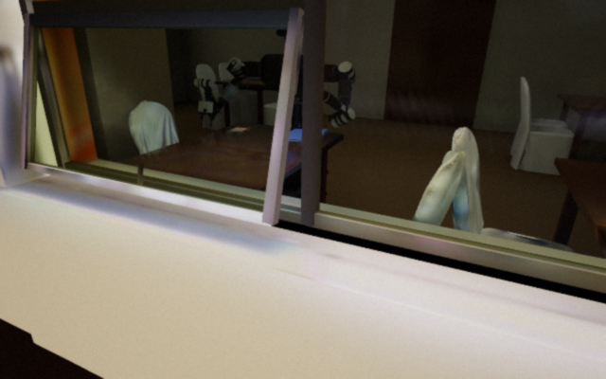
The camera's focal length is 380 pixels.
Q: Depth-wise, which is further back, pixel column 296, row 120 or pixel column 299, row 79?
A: pixel column 296, row 120
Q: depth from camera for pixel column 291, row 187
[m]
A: 3.04
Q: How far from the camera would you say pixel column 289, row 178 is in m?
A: 2.96
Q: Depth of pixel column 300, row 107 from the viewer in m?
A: 3.01
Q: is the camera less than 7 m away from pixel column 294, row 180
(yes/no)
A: yes
